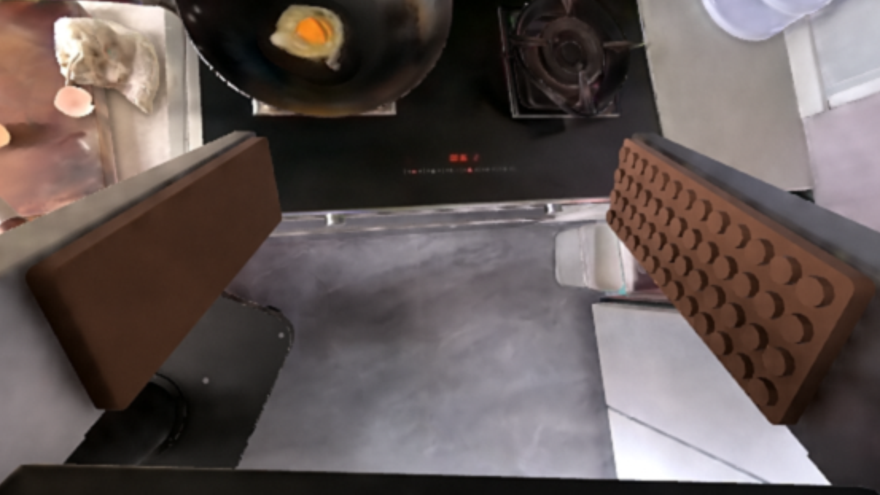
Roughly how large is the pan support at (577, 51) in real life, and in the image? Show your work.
Actual size ≈ 24.0 cm
Edge pixels: (526, 4), (620, 90)
Size in pixels = √((620 - 526)² + (90 - 4)²) = 127 px
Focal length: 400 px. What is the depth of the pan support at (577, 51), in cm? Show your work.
Distance = focal length · actual size / size in pixels = 400 · 24.0 / 127 = 75.6 cm
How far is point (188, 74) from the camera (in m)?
0.64
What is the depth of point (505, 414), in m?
1.48
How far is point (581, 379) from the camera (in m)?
1.56
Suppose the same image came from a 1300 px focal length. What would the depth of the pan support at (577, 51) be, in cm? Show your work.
Distance = focal length · actual size / size in pixels = 1300 · 24.0 / 127 = 245.7 cm
